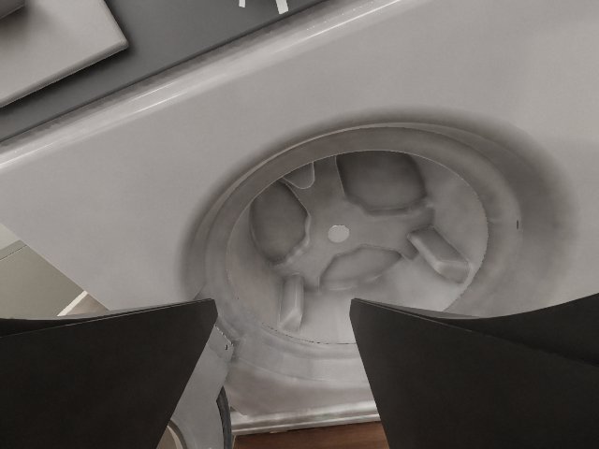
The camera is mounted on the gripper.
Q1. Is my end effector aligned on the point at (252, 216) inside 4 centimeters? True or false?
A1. false

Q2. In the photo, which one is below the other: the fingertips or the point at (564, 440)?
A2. In the photo, the point at (564, 440) is below the fingertips.

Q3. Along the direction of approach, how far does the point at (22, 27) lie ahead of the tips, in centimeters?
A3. Roughly 3.0 centimeters.

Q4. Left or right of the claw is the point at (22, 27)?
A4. Left for the point at (22, 27).

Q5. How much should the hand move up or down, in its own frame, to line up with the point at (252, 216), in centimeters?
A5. Move 1.9 centimeters down.

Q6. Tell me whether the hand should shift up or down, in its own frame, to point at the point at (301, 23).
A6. Move up.

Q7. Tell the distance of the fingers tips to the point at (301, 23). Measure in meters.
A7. Approximately 0.125 meters.

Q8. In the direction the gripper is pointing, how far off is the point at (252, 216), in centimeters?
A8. Something like 15.0 centimeters.

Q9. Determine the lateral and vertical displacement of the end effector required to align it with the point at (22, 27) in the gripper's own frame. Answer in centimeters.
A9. Move the gripper 9.8 centimeters left and 11.5 centimeters up.

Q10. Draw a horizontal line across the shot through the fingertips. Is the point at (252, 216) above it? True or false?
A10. True.

